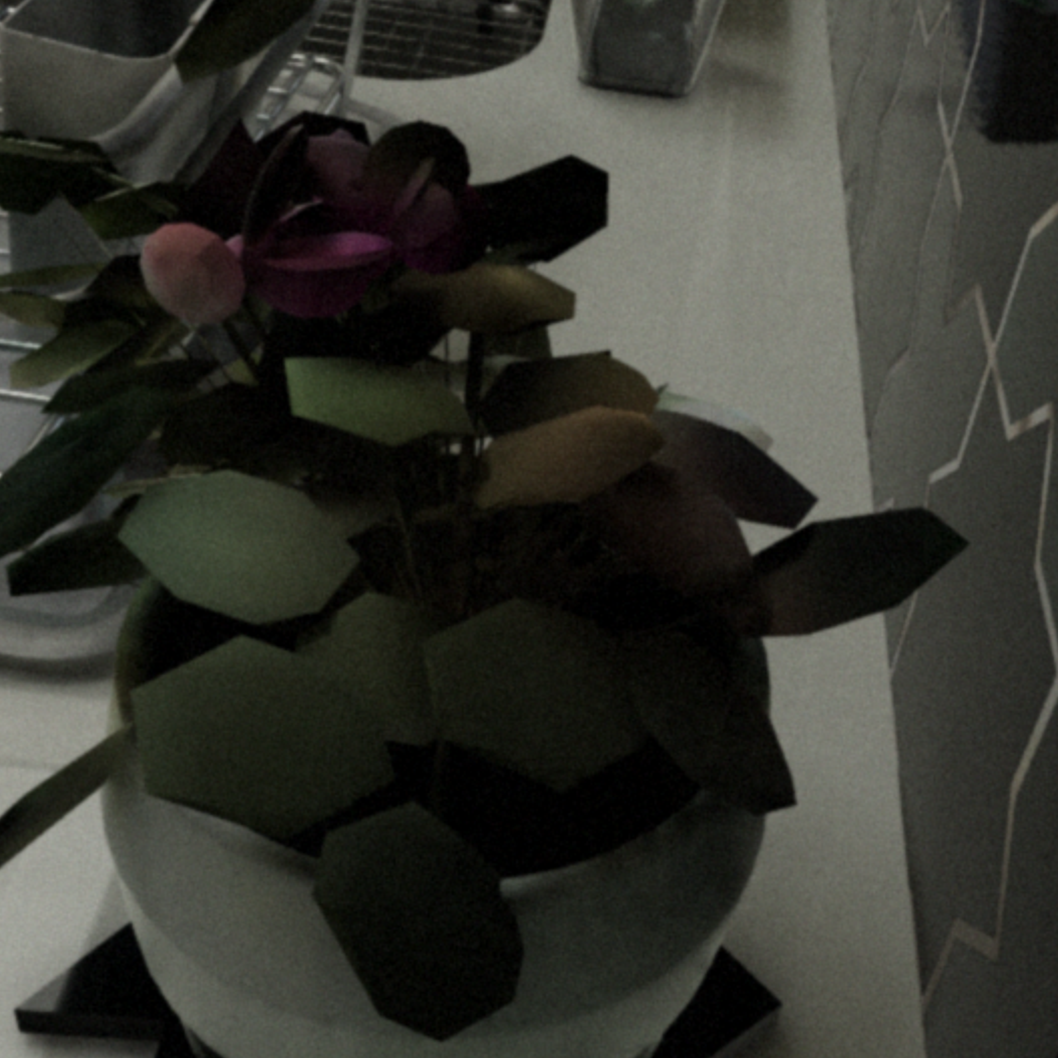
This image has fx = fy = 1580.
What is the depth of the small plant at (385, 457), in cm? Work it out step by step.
True size ≈ 15.3 cm
Edge pixels: (122, 889), (570, 154)
Size in the image = √((570 − 122)² + (889 − 154)²) = 861 px
Depth = focal length × true size ÷ size in the image = 1580 × 15.3 ÷ 861 = 28.1 cm
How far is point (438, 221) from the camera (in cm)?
23.2
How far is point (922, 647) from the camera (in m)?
0.40
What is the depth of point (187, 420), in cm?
26.0
